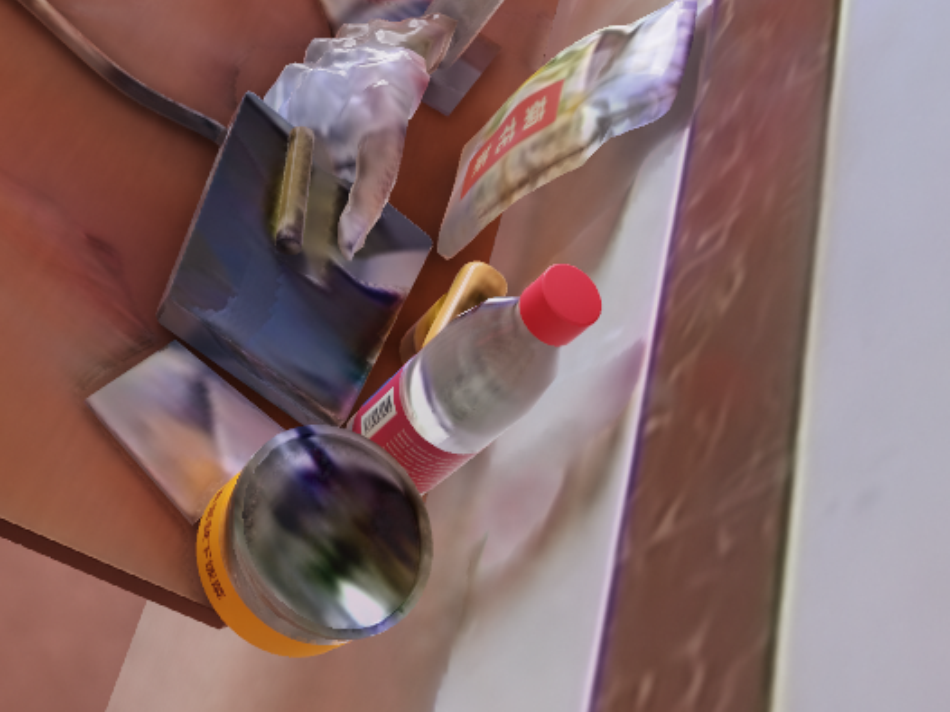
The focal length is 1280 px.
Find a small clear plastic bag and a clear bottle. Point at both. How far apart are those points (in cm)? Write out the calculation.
Small clear plastic bag: pixel (362, 96), depth: about 67.7 cm
Clear bottle: pixel (457, 403), depth: about 56.8 cm
Gap in the image plane: about 17.8 cm
Depth gap = 67.7 - 56.8 = 10.9 cm
Total distance = sqrt(gap in the image plane^2 + depth gap^2) = sqrt(17.8^2 + 10.9^2) = 20.9 cm
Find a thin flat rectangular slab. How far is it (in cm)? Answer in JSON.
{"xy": [174, 438], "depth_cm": 61.4}
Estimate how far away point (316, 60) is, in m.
0.71
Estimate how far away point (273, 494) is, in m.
0.57
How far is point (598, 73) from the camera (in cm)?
63.8
